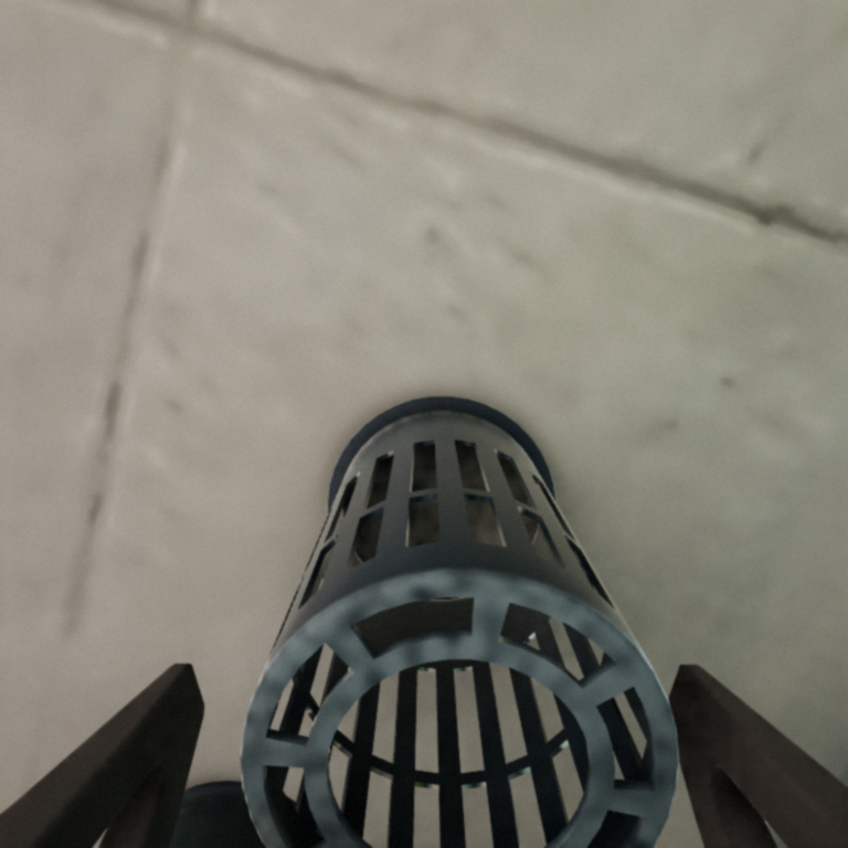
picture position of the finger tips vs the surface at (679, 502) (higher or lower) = lower
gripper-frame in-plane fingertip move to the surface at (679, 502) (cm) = right 8.8, then down 1.9
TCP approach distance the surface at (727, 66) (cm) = 12.3
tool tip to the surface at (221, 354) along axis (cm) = 9.9
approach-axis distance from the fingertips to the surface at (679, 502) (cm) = 8.3
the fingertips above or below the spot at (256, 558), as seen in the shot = below
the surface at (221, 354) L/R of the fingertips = left
